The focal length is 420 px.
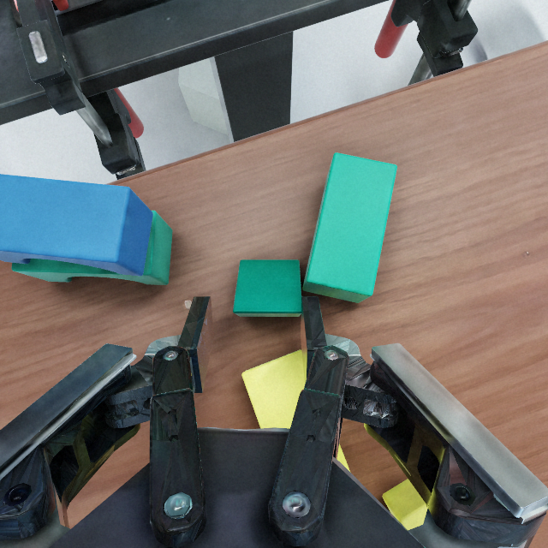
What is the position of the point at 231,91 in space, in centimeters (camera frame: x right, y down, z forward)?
(-4.6, -19.7, 45.3)

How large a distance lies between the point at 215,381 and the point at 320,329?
0.07 meters

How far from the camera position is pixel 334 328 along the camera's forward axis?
20.1 cm

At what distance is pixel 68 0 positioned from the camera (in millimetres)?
254

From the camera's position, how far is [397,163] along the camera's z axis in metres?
0.22

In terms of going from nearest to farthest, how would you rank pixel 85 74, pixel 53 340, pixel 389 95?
1. pixel 53 340
2. pixel 389 95
3. pixel 85 74

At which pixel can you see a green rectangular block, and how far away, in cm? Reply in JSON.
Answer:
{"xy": [356, 241], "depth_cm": 17.8}

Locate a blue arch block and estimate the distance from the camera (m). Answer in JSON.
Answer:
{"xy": [123, 235], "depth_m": 0.151}

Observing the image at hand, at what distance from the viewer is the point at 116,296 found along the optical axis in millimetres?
206

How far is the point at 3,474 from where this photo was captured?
0.10m

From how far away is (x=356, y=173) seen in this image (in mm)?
183

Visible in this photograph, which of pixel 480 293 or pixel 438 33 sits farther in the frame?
pixel 438 33

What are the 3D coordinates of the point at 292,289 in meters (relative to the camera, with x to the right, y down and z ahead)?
(0.008, 0.007, 0.186)

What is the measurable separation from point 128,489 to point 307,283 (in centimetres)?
10.5

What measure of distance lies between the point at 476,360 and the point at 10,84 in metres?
0.31

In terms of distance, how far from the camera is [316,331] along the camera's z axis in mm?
156

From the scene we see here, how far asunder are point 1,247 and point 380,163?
15.3 cm

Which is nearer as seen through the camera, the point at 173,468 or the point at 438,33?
the point at 173,468

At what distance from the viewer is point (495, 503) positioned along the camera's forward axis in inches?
3.66
